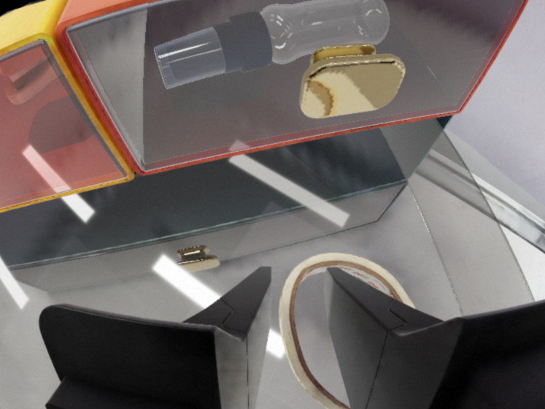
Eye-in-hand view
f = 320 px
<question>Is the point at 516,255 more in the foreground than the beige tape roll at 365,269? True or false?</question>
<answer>False.</answer>
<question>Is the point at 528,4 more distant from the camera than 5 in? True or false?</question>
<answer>True.</answer>
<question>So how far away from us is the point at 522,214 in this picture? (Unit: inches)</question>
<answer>Depth: 12.2 in.</answer>
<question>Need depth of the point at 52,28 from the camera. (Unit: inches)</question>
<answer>Approximately 2.4 in.</answer>
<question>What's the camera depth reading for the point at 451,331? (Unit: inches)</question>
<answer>Approximately 1.6 in.</answer>
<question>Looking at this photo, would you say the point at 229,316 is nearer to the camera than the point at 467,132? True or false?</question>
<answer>True.</answer>
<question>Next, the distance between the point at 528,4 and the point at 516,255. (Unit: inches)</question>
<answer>The distance is about 9.9 in.</answer>
